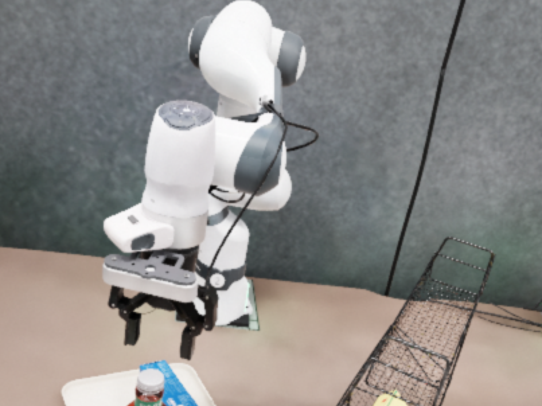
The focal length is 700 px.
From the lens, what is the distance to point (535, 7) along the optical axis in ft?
5.456

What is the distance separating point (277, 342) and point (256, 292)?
0.710 feet

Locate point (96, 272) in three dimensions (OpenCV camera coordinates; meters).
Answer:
(-0.433, 0.173, 1.765)

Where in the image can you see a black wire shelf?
(374, 359)

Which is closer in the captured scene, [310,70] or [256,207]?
[256,207]

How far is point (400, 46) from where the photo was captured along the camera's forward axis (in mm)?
1685

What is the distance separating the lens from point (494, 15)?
1.666 m

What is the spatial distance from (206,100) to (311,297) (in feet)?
1.872

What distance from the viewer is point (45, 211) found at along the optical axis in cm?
181.2

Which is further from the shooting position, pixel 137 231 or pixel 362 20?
pixel 362 20

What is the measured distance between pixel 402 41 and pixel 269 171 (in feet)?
2.855

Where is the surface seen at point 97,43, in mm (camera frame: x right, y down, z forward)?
(-397, -366, 1649)

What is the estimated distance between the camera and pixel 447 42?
1687 mm

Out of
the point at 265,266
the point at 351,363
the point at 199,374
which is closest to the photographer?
the point at 199,374

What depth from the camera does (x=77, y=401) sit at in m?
1.327

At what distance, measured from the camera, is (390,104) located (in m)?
1.743

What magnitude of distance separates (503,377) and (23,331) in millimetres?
1090

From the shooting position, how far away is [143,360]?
4.828 feet
